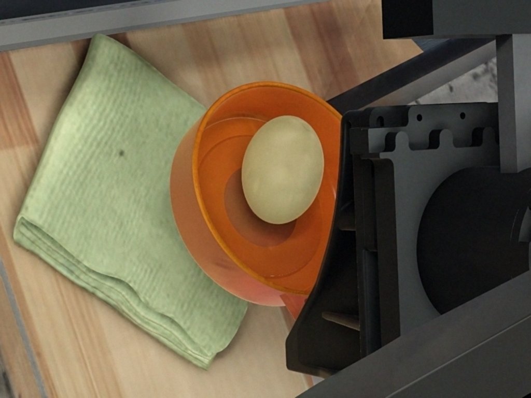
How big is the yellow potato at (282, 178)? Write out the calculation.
Real span ≈ 4.4 cm
Edges: (282, 116), (282, 223)
Apparent span = 223 - 116 = 107 px
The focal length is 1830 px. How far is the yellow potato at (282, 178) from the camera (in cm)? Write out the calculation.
Depth = focal length * real span / apparent span = 1830 * 4.4 / 107 = 75.3 cm
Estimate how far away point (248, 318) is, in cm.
78.5
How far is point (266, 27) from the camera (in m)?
0.843
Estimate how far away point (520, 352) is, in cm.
26.8
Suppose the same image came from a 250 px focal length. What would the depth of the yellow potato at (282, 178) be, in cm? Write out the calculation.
Depth = focal length * real span / apparent span = 250 * 4.4 / 107 = 10.3 cm
